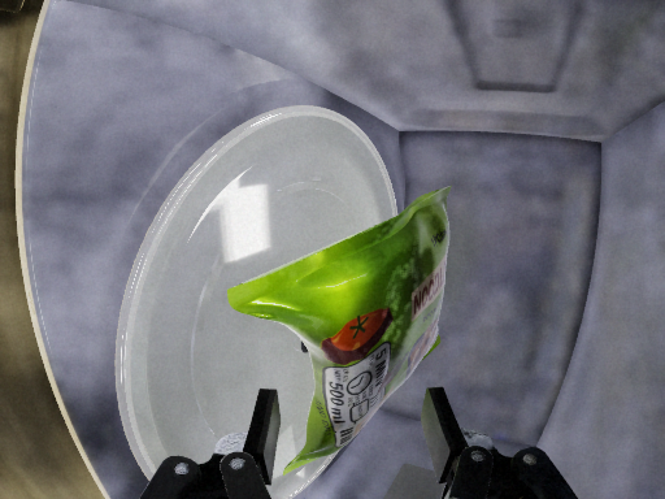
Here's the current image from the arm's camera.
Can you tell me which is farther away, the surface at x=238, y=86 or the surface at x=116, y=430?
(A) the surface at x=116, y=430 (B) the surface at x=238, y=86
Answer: (B)
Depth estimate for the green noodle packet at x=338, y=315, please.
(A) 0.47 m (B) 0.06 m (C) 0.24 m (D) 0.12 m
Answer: (D)
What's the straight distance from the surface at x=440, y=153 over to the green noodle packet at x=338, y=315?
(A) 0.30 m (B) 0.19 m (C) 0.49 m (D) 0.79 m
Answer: (B)
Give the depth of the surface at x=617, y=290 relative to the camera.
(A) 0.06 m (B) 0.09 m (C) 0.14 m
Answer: (C)
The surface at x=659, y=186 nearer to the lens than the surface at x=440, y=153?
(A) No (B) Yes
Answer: (B)
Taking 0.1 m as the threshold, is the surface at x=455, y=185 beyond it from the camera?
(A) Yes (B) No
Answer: (A)
